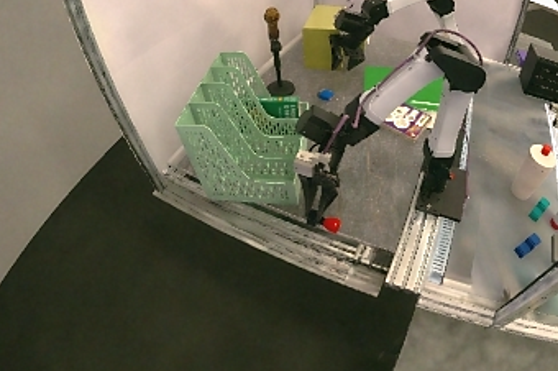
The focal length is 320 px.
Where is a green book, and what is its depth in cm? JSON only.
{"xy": [288, 104], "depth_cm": 91.1}
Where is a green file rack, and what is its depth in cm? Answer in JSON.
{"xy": [197, 117], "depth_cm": 72.4}
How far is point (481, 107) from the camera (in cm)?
109.4
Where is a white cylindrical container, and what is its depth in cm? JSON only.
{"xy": [522, 191], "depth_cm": 77.9}
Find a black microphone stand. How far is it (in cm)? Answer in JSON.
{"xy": [288, 91], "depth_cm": 114.2}
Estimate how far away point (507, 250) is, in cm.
70.0
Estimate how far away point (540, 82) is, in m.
1.11
